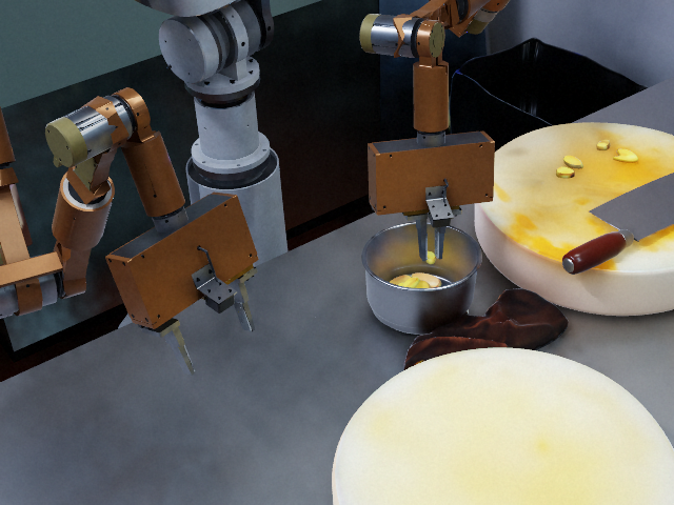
Taking the steel cleaver @ column 647, row 201 as the reference, the spot at pixel column 39, row 182 is farther away by 0.62 m.
Depth-wise, of the spot at pixel column 414, row 84 and the spot at pixel column 119, row 167, the nearer is the spot at pixel column 414, row 84.
In the comparison between the spot at pixel column 201, row 201 and the spot at pixel column 668, row 315, the closer to the camera is the spot at pixel column 201, row 201.
Looking through the camera, the spot at pixel column 425, row 104 is about 1.30 m away.
The range from the camera to the spot at pixel column 207, row 13 is 1.59 m.
The straight-line distance between the steel cleaver @ column 647, row 201 and the spot at pixel column 119, row 167 is 1.14 m.
